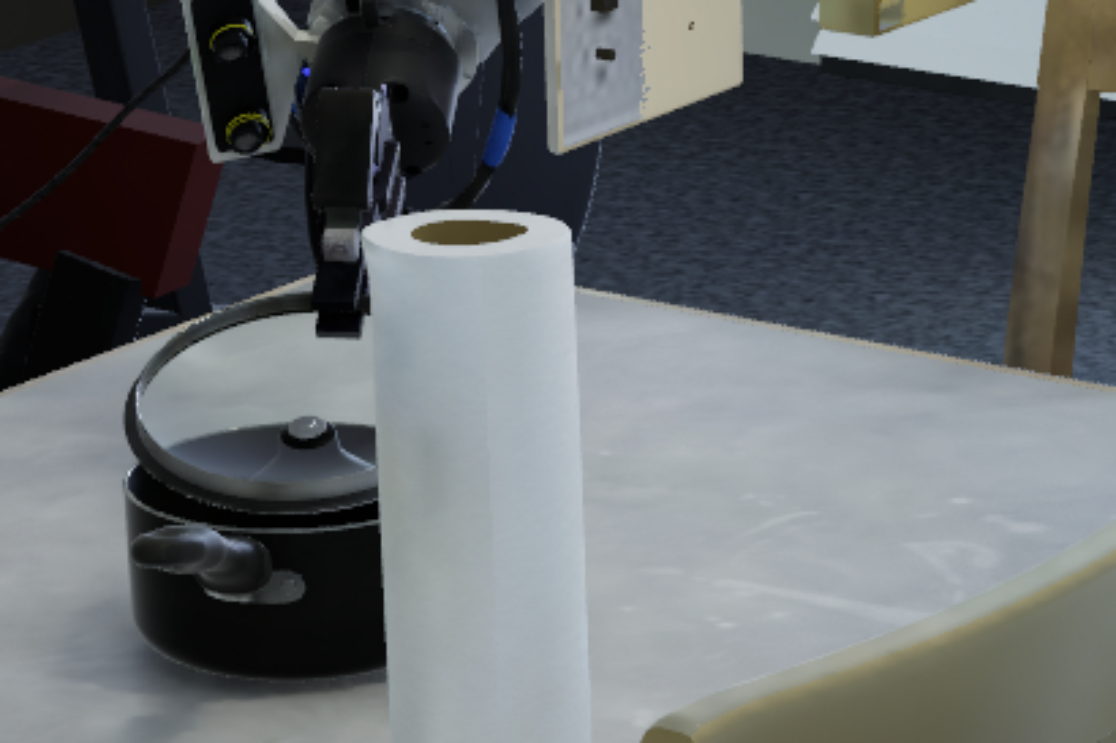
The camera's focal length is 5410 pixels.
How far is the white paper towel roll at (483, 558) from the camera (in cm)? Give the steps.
Actual span ~ 8.4 cm
Edges: (381, 564), (585, 553)
Span in the image = sqrt((585 - 381)**2 + (564 - 553)**2) = 204 px
Depth = focal length * actual span / span in the image = 5410 * 8.4 / 204 = 222.8 cm
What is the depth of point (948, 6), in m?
1.972
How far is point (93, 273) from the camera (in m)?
4.579
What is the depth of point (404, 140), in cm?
267.8
